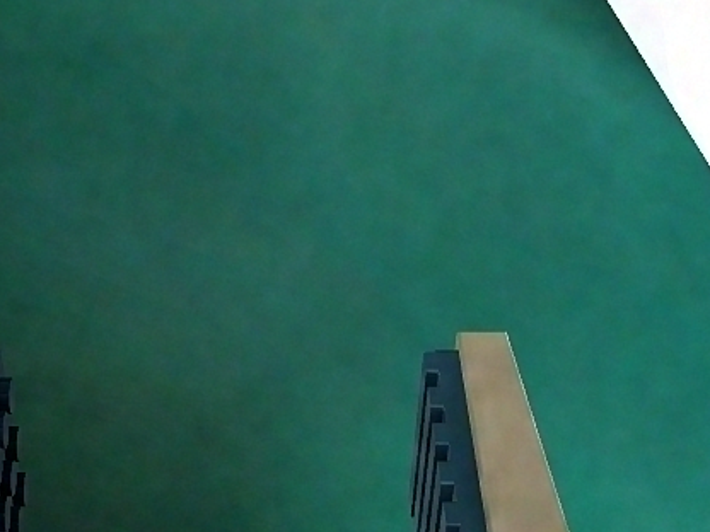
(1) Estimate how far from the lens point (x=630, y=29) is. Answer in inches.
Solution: About 9.3 inches.
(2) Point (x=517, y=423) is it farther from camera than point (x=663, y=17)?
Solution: no
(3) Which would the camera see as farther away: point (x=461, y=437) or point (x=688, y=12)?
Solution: The farther one is point (x=688, y=12).
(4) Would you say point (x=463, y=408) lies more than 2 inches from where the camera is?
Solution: yes
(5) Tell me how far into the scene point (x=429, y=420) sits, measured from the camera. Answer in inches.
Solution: Roughly 4.7 inches from the viewpoint.
